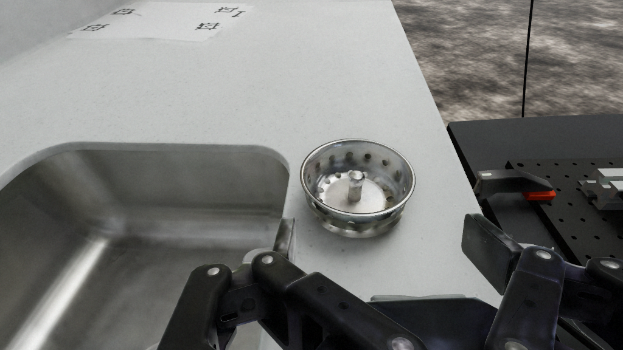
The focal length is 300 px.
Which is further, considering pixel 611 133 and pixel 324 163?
pixel 611 133

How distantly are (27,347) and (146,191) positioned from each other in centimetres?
18.4

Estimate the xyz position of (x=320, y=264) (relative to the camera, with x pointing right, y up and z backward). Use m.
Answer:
(0.006, -0.059, -0.201)

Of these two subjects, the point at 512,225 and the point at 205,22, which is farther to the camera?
the point at 205,22

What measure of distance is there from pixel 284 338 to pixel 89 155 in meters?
0.341

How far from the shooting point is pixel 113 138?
1.033 ft

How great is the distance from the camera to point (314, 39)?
1.656ft

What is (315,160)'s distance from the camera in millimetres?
239

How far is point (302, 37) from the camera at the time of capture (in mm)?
513

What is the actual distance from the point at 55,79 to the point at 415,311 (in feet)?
1.772

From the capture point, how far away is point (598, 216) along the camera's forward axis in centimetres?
38.0

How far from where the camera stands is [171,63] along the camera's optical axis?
451mm

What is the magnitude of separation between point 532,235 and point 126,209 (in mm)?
518

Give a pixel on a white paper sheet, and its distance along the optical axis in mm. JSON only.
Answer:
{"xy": [193, 19], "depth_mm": 602}

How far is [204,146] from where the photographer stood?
30.5cm

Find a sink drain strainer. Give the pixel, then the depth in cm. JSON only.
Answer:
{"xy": [333, 188], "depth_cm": 24.5}

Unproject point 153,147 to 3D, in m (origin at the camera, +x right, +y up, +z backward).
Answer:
(-0.161, 0.028, -0.311)

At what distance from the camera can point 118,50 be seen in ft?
1.626

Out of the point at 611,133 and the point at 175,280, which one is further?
the point at 611,133
